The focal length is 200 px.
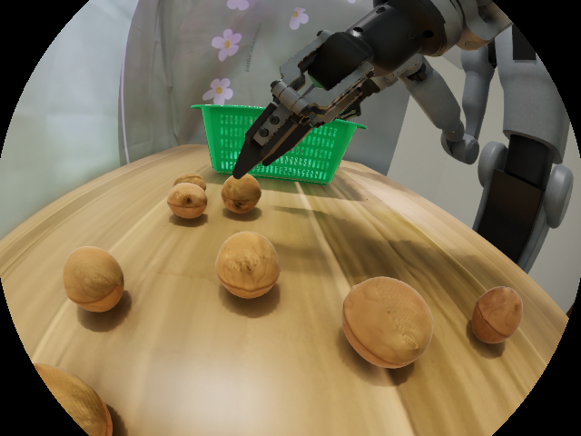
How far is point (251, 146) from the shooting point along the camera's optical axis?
12.8 cm

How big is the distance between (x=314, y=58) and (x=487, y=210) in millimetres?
551

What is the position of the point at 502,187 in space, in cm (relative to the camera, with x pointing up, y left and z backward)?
(7.2, -50.0, -29.1)

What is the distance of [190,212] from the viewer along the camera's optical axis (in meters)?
0.15

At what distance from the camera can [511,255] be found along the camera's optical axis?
0.878 feet

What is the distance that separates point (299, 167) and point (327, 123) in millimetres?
76

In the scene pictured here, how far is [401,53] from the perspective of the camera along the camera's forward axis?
9.4 cm

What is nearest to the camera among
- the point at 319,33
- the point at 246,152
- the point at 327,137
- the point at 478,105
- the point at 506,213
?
the point at 319,33

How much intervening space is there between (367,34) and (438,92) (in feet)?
1.40

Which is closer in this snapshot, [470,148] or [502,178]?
[502,178]

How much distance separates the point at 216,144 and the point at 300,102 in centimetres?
20.7

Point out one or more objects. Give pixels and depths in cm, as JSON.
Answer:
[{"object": "brown walnut", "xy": [242, 270], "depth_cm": 8.2}]

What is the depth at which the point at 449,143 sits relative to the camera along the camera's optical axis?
463 millimetres

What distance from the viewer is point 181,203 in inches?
5.64

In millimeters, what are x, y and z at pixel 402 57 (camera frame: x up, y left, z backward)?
(114, -80, -98)

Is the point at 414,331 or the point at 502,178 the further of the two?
the point at 502,178

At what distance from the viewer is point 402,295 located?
0.207 ft

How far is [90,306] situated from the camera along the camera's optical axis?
5.1 cm
